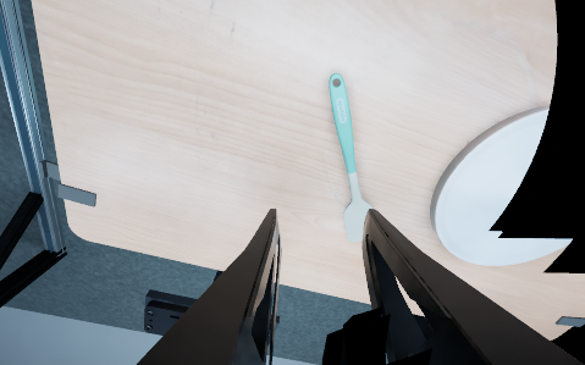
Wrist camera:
Which one's further back, pixel (115, 59) or pixel (476, 187)? Tell me briefly.
It's pixel (476, 187).

Which one's further back, the teal spatula at (352, 214) or pixel (28, 77)? Tell me briefly.
It's pixel (28, 77).

Which one's further back, pixel (33, 164) or pixel (541, 346)? Tell me briefly.
It's pixel (33, 164).

Which one's further back, pixel (196, 286) or pixel (472, 225)? Tell me briefly.
It's pixel (196, 286).

Using depth, how far is pixel (196, 286) from the teal spatula at (352, 214)? Tell me briefly.
Straight line: 126.0 centimetres.

If you measured straight from pixel (541, 346) to pixel (472, 225) with a ruler, what would you get? Tell me briefly.
Roughly 28.4 centimetres.

What's the length of the vector from pixel (28, 77) to pixel (33, 164)? Tell me briefly.
Roughly 33.0 centimetres.

